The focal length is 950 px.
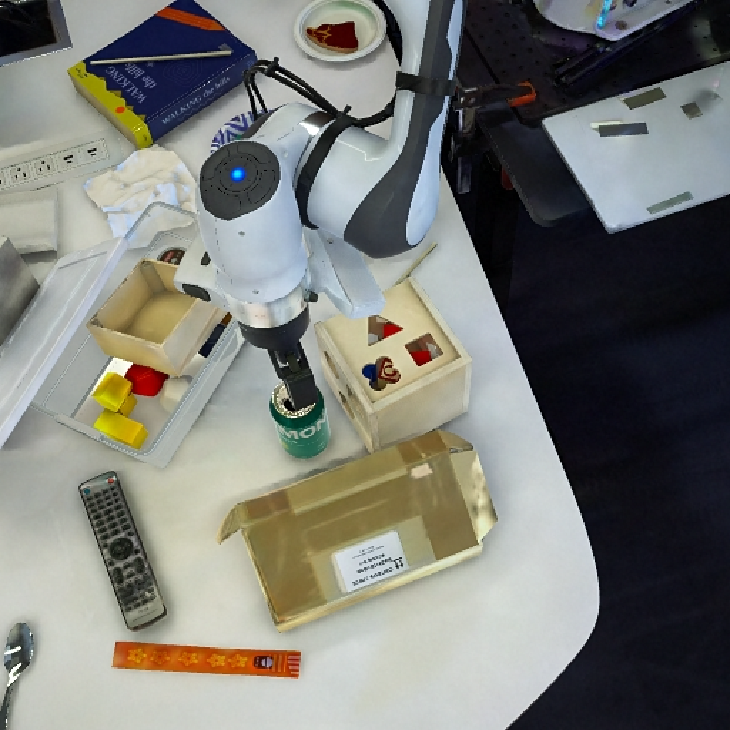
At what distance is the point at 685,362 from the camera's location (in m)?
2.095

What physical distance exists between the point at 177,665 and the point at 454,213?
2.388ft

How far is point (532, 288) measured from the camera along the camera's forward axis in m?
2.205

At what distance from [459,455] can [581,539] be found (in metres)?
0.196

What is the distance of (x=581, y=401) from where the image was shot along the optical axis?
2.064 metres

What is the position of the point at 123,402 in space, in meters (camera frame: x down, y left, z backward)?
(0.049, 0.315, -1.241)

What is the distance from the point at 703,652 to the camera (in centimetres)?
180.7

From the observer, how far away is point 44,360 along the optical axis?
1.149m

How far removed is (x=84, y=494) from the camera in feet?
3.918

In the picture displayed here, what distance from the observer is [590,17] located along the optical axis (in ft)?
4.108

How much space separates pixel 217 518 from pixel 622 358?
1.203 m

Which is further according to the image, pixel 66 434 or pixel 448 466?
pixel 66 434

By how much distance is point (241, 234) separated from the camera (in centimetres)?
78.1

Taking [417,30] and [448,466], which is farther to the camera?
[448,466]

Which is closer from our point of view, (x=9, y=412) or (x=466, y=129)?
(x=9, y=412)

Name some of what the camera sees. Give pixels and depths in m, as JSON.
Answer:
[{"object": "remote", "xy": [129, 592], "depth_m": 1.130}, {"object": "translucent bin lid", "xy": [86, 275], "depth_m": 1.247}, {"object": "blue book", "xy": [188, 83], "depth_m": 1.484}, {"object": "cardboard box", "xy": [337, 538], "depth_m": 1.081}, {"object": "small wooden box", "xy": [136, 314], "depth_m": 1.311}, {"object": "wooden shape sorter cube", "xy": [448, 379], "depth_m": 1.130}]

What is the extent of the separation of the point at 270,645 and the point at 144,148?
30.69 inches

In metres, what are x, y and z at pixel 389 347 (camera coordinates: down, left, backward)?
(-0.021, -0.030, -1.147)
